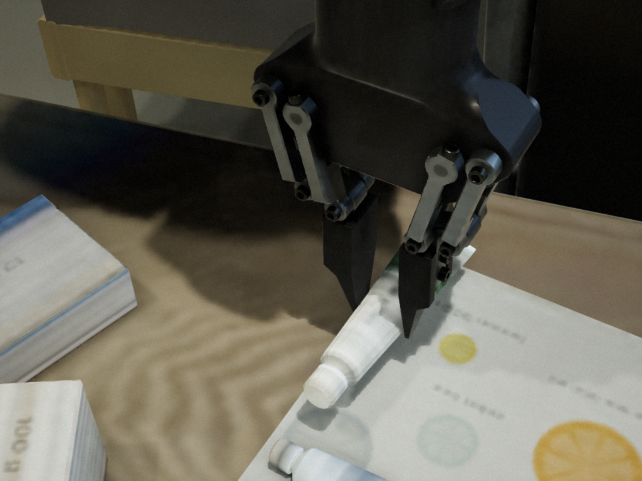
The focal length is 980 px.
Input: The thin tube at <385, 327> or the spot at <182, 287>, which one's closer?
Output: the thin tube at <385, 327>
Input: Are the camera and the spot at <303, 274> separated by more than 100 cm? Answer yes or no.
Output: no
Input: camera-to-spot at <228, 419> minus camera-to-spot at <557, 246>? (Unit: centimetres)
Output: -6.2 cm
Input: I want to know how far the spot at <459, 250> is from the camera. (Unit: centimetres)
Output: 33.1 cm
